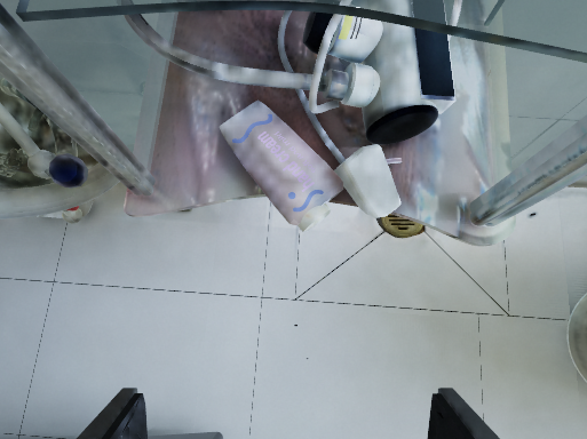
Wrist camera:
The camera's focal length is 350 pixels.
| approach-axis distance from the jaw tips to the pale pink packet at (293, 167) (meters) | 0.25 |
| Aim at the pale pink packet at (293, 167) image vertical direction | up |
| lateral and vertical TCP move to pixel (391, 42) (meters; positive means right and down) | (0.09, -0.19) |
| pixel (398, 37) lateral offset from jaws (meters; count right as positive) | 0.10 |
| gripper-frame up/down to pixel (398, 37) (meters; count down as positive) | -0.19 |
